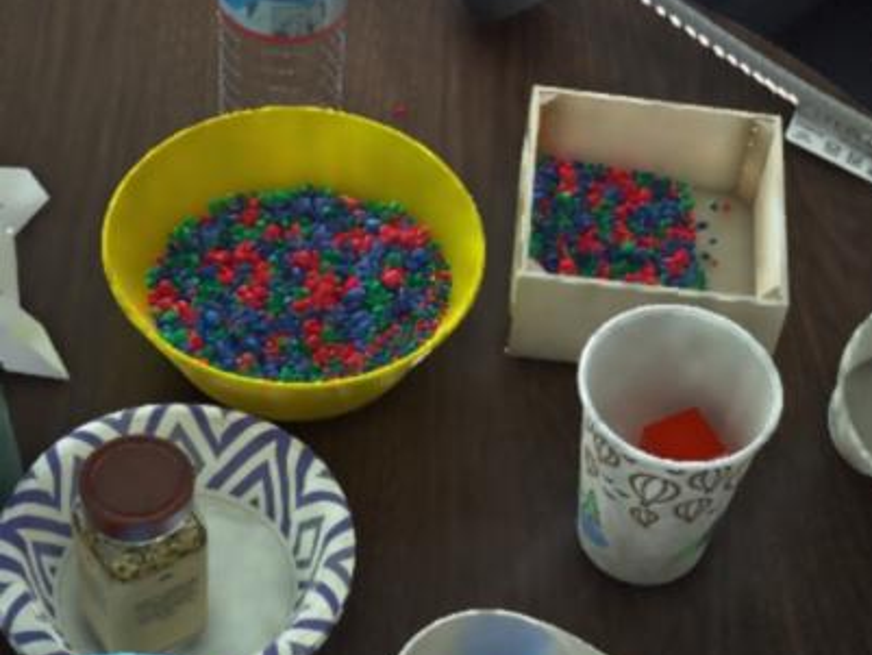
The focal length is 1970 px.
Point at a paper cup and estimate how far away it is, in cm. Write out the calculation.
Location: (640, 375)
Opposite edges: (680, 305), (680, 576)
Size in pixels = 576 - 305 = 271 px
Physical size: about 12.9 cm
Distance from the camera = focal length * physical size / size in pixels = 1970 * 12.9 / 271 = 93.8 cm
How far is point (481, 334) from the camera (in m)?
0.991
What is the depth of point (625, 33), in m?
1.152
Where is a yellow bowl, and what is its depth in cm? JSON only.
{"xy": [342, 244], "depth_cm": 98.6}
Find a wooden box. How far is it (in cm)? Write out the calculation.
Location: (751, 142)
Opposite edges: (517, 221), (787, 242)
Size in pixels = sqrt((787 - 517)^2 + (242 - 221)^2) = 271 px
Physical size: about 13.4 cm
Distance from the camera = focal length * physical size / size in pixels = 1970 * 13.4 / 271 = 97.4 cm
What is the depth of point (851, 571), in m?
0.938
